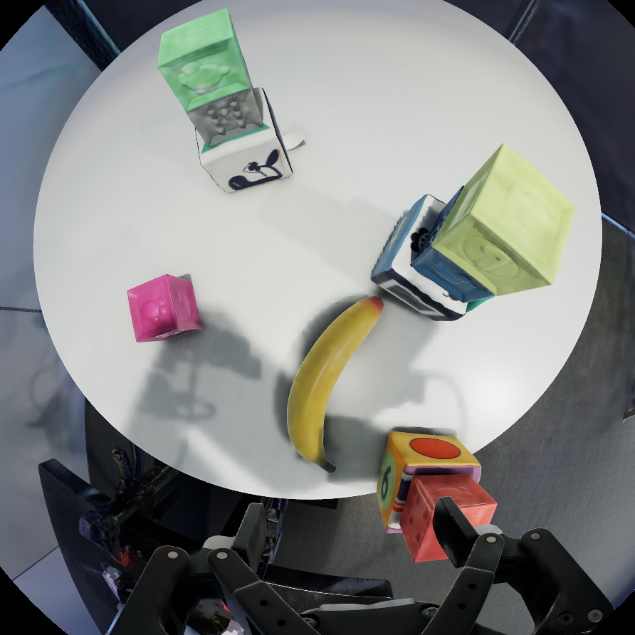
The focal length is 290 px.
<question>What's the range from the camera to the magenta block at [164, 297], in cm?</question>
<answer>24.6</answer>
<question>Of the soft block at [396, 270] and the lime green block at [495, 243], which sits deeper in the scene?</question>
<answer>soft block</answer>
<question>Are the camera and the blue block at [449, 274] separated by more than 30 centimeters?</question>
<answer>No</answer>
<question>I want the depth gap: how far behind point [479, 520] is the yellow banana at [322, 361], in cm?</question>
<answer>10.0</answer>
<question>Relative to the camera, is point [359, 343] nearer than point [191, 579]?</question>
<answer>No</answer>
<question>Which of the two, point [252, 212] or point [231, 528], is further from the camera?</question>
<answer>point [231, 528]</answer>
